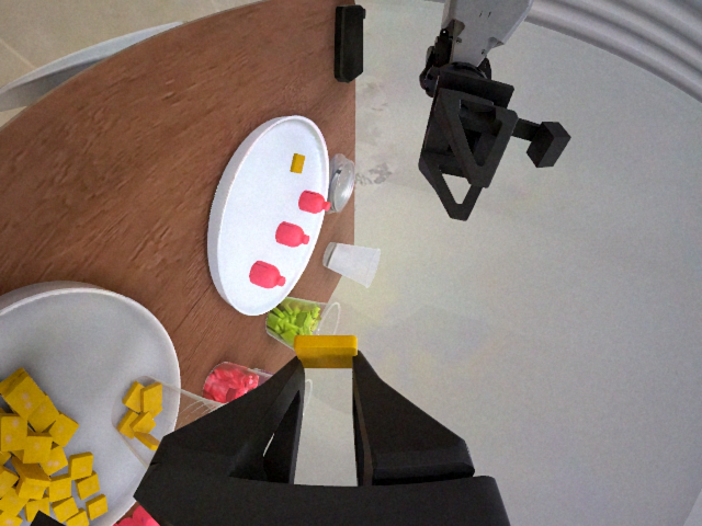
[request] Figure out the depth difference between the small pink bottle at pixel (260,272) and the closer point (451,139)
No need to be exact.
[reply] approximately 13 centimetres
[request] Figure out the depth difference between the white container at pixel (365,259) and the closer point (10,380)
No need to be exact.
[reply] approximately 47 centimetres
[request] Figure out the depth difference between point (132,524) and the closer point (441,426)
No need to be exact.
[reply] approximately 15 centimetres
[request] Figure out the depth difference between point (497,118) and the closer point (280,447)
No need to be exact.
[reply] approximately 12 centimetres
